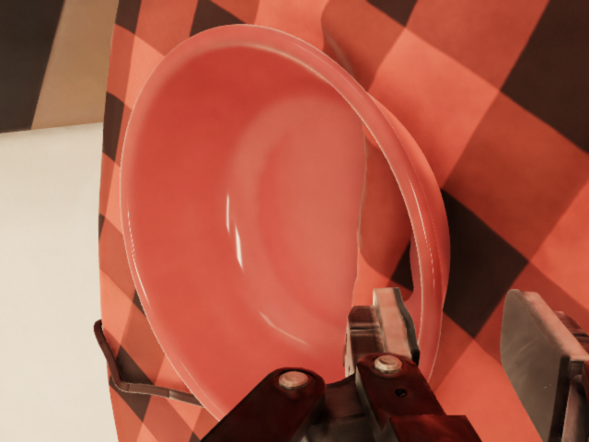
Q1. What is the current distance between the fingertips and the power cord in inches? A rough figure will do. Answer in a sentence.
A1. Measured at the fingertips, my distance to the power cord is 12 in.

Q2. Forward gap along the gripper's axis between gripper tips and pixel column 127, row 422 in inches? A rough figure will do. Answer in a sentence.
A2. Only counting the approach direction, pixel column 127, row 422 is forward of the fingertip plane by 9 in.

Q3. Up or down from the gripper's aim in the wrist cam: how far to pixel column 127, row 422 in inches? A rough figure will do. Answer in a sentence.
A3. The TCP, moving up or down in the tool frame to center on pixel column 127, row 422, needs to go 8 in down.

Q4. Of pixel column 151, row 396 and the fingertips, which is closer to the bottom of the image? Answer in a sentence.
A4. Pixel column 151, row 396 is closer to the bottom edge than the fingertips.

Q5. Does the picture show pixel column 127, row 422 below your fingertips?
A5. Yes.

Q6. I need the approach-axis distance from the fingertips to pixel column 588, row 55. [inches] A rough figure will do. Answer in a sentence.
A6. Along the gripper's pointing direction, pixel column 588, row 55 lies ahead of the fingertips by 2 in.

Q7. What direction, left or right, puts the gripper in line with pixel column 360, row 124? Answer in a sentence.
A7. Pixel column 360, row 124 is positioned to the gripper's left.

